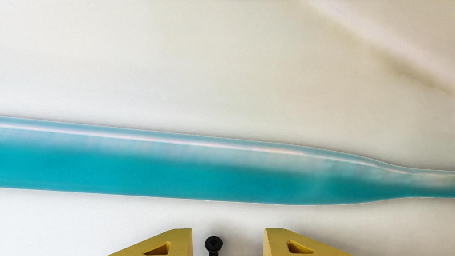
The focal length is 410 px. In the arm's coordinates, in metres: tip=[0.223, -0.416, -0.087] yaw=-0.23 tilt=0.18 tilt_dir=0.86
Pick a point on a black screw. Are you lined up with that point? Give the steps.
Black screw: at (215, 241)
Where the gripper would land: (224, 216)
Gap right in the picture ≈ -0.002 m
Gap up in the picture ≈ -0.006 m
Picture right, in the arm's axes = (cos(yaw), sin(yaw)) = (cos(-0.23), sin(-0.23)) = (0.974, -0.228)
Picture up, in the arm's axes = (-sin(yaw), cos(yaw)) = (0.228, 0.974)
Move = gap right × picture right + gap up × picture up = -0.002 × (0.974, -0.228) + (-0.006) × (0.228, 0.974) = (-0.003, -0.005) m
Goal = tip + move = (0.223, -0.416) + (-0.003, -0.005) = (0.220, -0.421) m
Distance to move = √((-0.003)² + (-0.005)²) = 0.006 m
Lined up (within 0.02 m)? 0.006 < 0.02, so yes
